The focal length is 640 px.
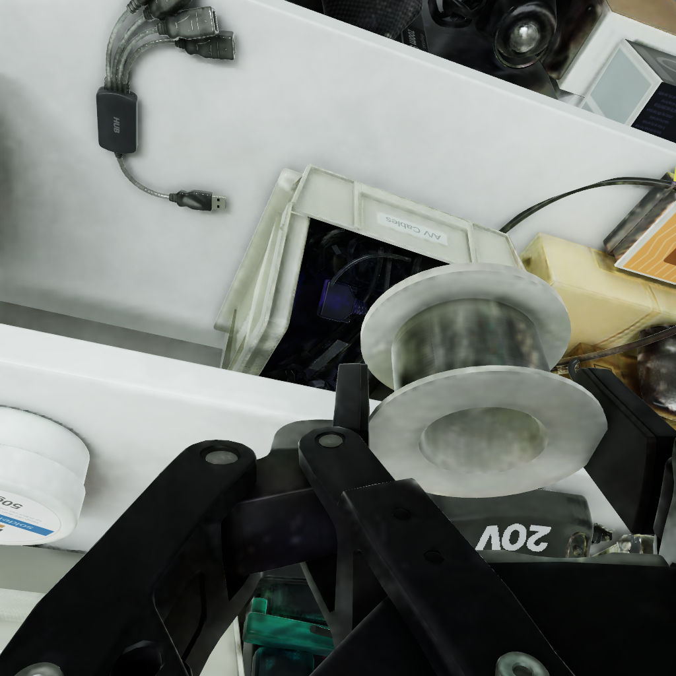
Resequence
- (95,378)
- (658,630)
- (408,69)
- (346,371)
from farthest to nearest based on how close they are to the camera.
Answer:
(408,69)
(95,378)
(346,371)
(658,630)

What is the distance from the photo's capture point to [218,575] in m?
0.098

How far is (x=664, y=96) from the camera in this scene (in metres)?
0.636

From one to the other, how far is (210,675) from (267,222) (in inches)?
14.68

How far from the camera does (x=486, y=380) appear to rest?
0.126 meters

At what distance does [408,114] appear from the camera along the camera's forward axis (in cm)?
49.7

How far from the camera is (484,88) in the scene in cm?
47.9

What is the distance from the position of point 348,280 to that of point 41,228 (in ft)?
0.947

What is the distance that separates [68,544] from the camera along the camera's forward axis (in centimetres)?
34.7

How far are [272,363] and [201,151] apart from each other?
7.54 inches

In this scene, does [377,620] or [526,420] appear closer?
[377,620]

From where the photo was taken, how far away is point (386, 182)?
547 mm

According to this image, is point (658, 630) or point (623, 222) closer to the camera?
point (658, 630)

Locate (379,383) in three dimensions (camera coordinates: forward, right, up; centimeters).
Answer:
(69.4, 4.5, -4.9)

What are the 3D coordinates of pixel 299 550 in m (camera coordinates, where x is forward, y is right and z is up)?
(0.111, -0.007, -0.037)

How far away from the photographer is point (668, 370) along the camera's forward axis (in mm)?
576

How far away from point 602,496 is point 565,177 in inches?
13.02
